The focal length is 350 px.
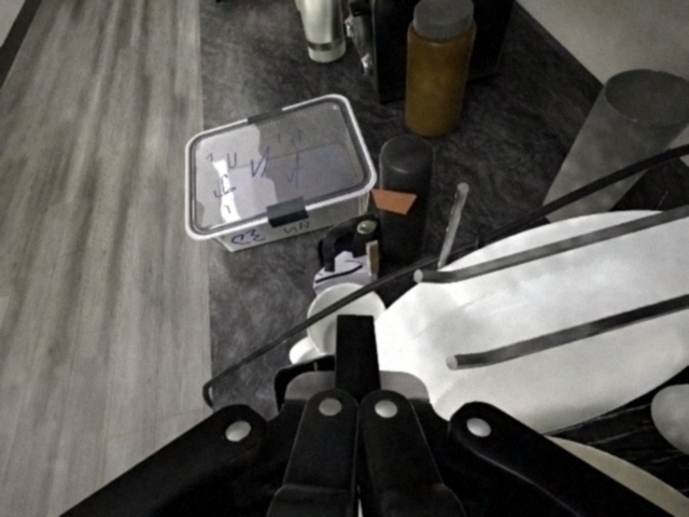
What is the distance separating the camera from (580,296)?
0.154m

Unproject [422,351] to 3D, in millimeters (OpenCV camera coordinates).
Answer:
(40, 47, 178)

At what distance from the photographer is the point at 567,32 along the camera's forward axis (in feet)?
1.696

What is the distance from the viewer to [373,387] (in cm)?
8.5

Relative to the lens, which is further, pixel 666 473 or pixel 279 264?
pixel 279 264

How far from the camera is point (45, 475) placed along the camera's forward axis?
1.233 meters

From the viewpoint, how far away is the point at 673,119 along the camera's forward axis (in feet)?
1.209

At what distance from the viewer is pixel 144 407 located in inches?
51.50

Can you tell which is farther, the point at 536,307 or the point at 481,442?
the point at 536,307

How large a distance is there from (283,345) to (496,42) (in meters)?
0.616

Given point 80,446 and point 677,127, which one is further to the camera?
point 80,446

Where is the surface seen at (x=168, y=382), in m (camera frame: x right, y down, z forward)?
(-0.674, 0.476, 1.344)

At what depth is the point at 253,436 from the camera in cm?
6.8

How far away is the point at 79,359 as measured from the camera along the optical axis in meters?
1.438

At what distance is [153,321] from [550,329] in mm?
1616

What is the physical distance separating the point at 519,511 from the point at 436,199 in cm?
50.6

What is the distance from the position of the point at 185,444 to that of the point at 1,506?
1.804m
